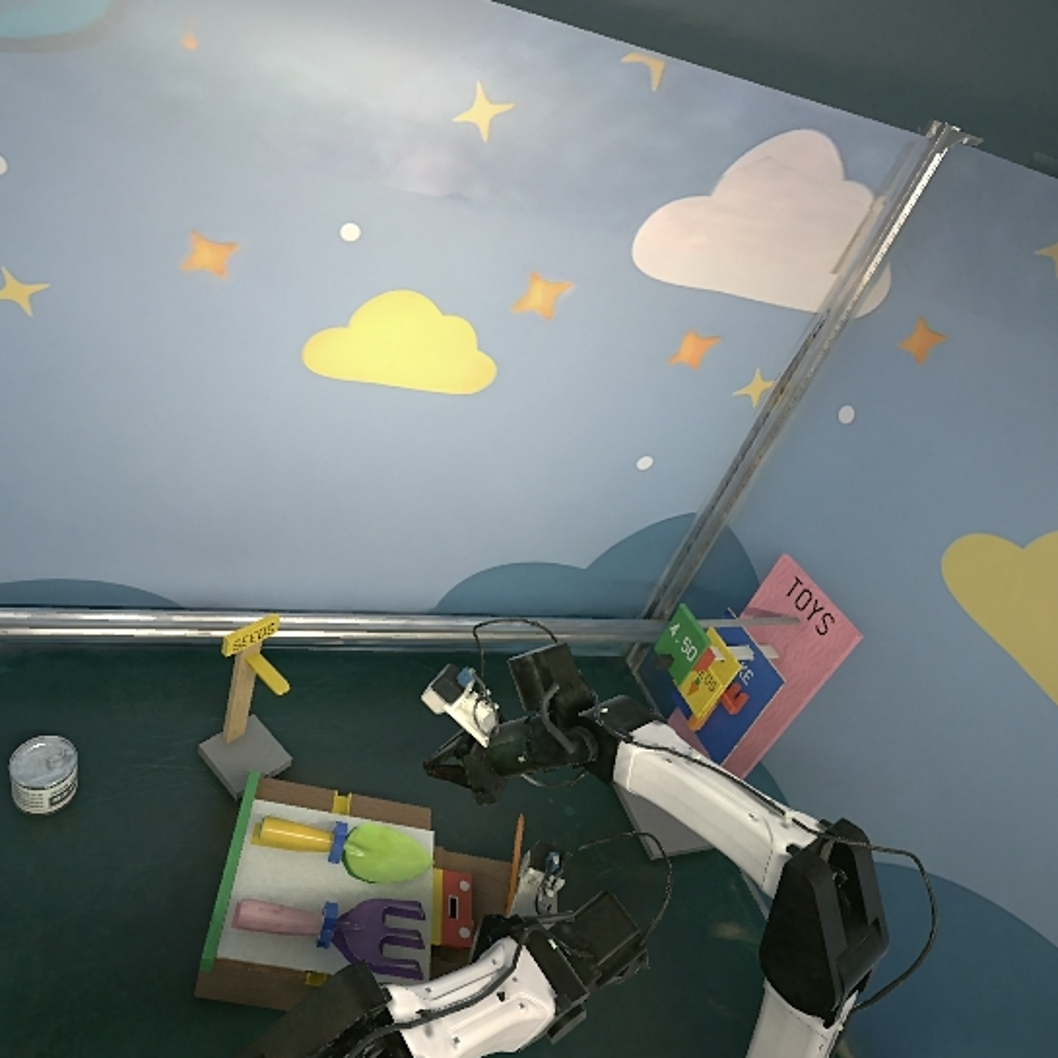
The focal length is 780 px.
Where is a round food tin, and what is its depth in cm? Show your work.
Position in the image: (35, 781)
Edge pixels: (43, 735), (43, 815)
Size in pixels = 815 - 735 = 80 px
Real size ≈ 9.3 cm
Depth = focal length · real size / size in pixels = 780 · 9.3 / 80 = 90.7 cm
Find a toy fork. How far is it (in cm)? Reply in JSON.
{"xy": [371, 930], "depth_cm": 83.0}
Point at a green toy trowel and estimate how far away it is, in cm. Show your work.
Position in the image: (367, 860)
Edge pixels: (374, 883), (399, 832)
Size in pixels = √((399 - 374)² + (883 - 832)²) = 57 px
Real size ≈ 6.8 cm
Depth = focal length · real size / size in pixels = 780 · 6.8 / 57 = 93.1 cm
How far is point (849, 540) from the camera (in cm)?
106.0
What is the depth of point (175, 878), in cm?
92.7
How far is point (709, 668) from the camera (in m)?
1.041
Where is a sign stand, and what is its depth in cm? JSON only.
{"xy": [247, 750], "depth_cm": 106.6}
